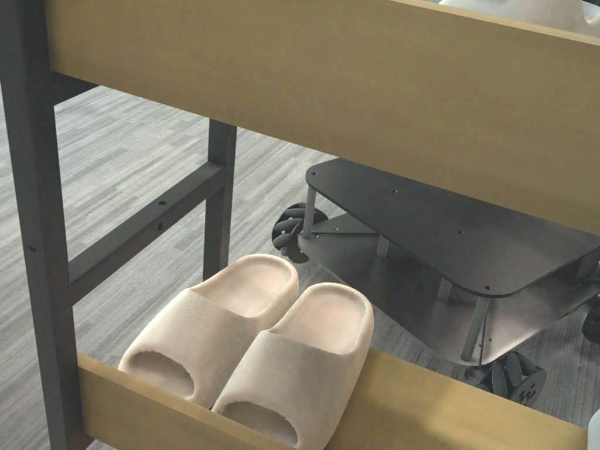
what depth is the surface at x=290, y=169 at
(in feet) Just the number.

7.1

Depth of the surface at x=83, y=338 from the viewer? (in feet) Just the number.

4.7

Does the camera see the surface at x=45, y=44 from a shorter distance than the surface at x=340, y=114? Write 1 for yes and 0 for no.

0

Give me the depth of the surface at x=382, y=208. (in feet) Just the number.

4.6

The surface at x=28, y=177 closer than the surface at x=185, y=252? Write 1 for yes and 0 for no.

1

